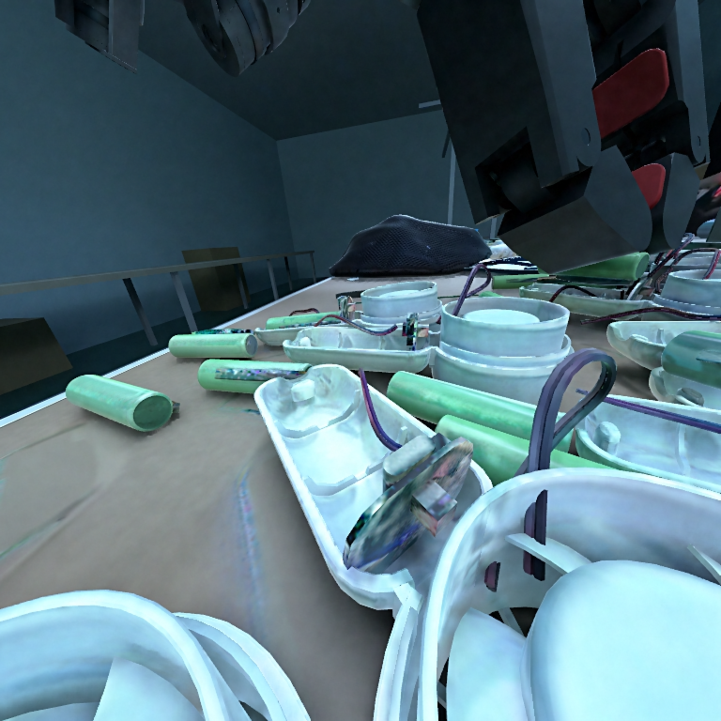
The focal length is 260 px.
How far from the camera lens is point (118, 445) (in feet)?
0.290

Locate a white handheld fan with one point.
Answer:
[406, 556]

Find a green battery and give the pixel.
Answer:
(109, 394)

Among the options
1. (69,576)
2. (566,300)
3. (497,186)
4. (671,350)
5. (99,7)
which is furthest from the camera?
(99,7)

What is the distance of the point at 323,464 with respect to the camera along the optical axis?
2.49 inches

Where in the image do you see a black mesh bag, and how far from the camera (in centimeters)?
(432, 250), 39.1 centimeters

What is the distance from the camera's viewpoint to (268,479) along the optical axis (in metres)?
0.070

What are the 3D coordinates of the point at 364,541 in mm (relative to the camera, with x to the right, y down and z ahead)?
(1, 23, 33)

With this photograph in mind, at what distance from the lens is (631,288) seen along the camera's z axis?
140mm

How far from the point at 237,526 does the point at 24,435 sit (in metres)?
0.106

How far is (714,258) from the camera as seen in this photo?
12.6 centimetres

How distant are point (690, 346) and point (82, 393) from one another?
19.8cm

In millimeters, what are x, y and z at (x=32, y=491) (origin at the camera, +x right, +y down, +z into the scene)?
(-91, 36, 73)

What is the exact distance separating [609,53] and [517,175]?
126 millimetres

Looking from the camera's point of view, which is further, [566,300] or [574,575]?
[566,300]

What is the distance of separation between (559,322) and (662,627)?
3.00 inches

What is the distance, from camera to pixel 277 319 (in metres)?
0.162

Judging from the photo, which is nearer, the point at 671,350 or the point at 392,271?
the point at 671,350

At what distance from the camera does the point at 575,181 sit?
4.20 inches

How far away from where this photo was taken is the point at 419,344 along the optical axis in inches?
4.80
